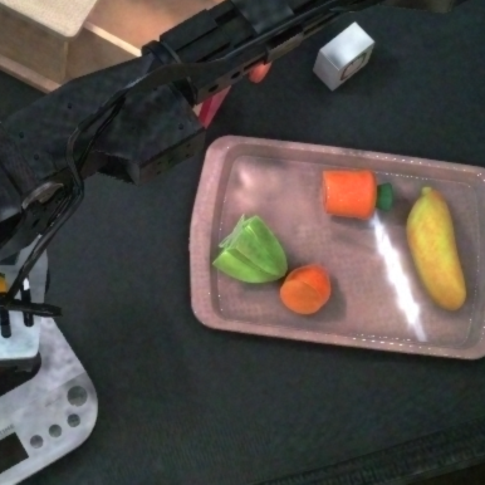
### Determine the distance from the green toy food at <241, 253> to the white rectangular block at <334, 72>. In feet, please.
0.5

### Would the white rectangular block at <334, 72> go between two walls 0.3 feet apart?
yes

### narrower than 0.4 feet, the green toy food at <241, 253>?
yes

